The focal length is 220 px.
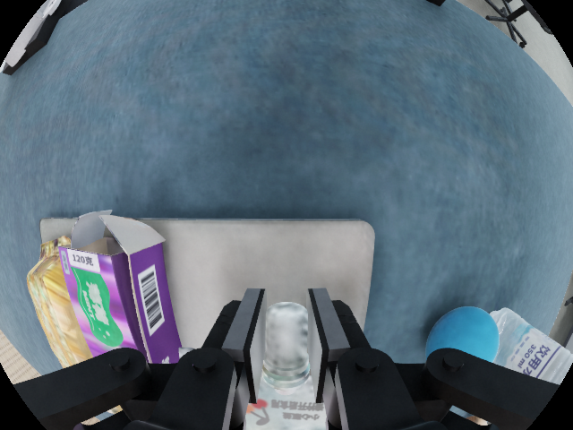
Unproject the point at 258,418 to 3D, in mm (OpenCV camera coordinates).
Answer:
(-12, 87, 66)

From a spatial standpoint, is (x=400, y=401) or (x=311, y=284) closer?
(x=400, y=401)

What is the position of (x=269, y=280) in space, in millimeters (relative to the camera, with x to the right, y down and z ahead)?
(-10, 38, 124)

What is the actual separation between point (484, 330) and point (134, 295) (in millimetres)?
214

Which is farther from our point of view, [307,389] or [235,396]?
[307,389]

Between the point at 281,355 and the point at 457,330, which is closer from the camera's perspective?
the point at 281,355

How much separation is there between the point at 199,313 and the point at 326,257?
8.9 centimetres

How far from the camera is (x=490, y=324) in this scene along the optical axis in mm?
96

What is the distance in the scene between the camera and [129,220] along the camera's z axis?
105 millimetres

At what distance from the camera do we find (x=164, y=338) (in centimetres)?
10.9

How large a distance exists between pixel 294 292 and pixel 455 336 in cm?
12.0

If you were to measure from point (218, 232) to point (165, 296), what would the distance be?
56mm

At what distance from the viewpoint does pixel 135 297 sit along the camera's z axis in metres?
0.085

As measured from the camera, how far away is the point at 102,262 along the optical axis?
0.263 feet

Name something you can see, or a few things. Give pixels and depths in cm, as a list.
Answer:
- purple box (109, 283): 8.1 cm

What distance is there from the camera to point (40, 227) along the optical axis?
0.123 m

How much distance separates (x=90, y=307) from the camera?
0.274 feet

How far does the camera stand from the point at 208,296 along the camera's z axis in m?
0.126
